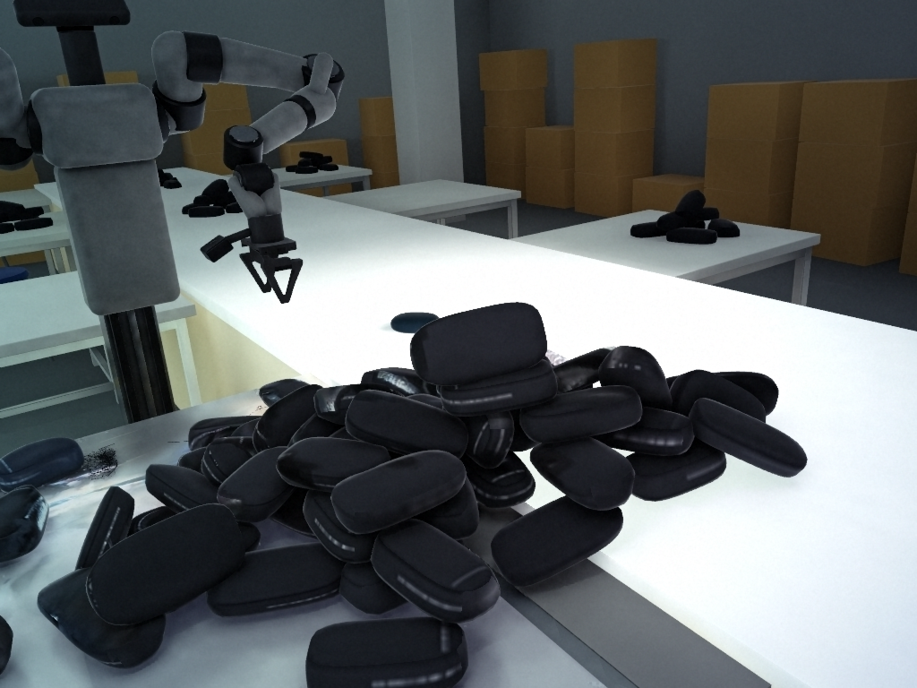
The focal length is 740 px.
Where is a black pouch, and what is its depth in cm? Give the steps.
Location: (181, 573)
Edge pixels: (146, 527), (183, 602)
Size in the image = sqrt((183 - 146)**2 + (602 - 527)**2) = 84 px
Physical size ~ 8.2 cm
Depth = focal length * physical size / size in the image = 740 * 8.2 / 84 = 72.2 cm
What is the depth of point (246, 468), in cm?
88.7
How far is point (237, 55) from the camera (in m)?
1.359
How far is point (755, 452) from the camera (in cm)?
86.8
